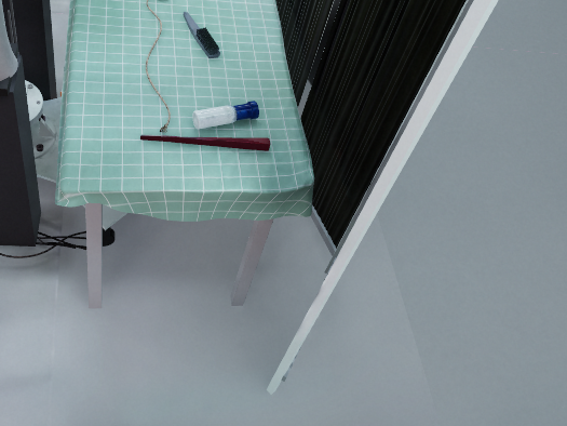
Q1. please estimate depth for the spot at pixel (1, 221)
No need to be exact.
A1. The spot at pixel (1, 221) lies at roughly 200 cm from the camera.

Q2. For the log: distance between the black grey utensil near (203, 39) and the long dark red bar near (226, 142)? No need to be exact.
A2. The distance from the black grey utensil near (203, 39) to the long dark red bar near (226, 142) is 38 cm.

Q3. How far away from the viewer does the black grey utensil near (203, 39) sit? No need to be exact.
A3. The camera is separated from the black grey utensil near (203, 39) by 179 cm.

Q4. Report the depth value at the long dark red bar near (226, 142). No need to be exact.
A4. From the lens, the long dark red bar near (226, 142) is about 159 cm away.

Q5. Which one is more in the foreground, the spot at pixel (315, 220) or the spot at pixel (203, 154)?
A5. Of the spot at pixel (315, 220) and the spot at pixel (203, 154), nearest the camera position is the spot at pixel (203, 154).

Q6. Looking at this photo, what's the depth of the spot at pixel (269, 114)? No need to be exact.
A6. Measured from the camera, the spot at pixel (269, 114) is 171 cm away.

